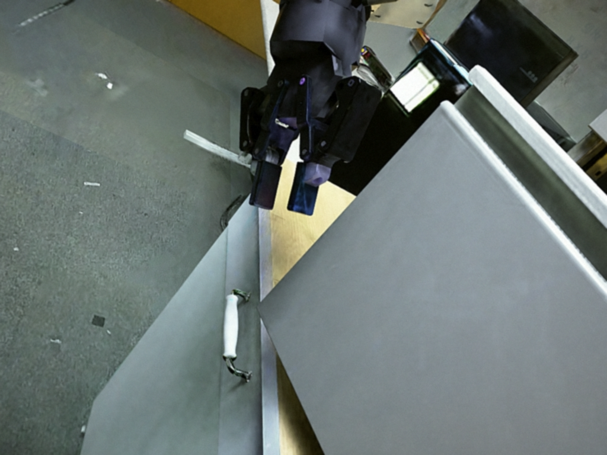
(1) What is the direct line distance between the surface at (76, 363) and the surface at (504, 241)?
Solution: 1.33m
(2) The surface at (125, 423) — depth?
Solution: 1.00m
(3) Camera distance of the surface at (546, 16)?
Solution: 1.92m
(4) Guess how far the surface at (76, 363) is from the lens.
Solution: 1.44m
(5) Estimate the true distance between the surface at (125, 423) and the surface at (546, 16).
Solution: 1.82m
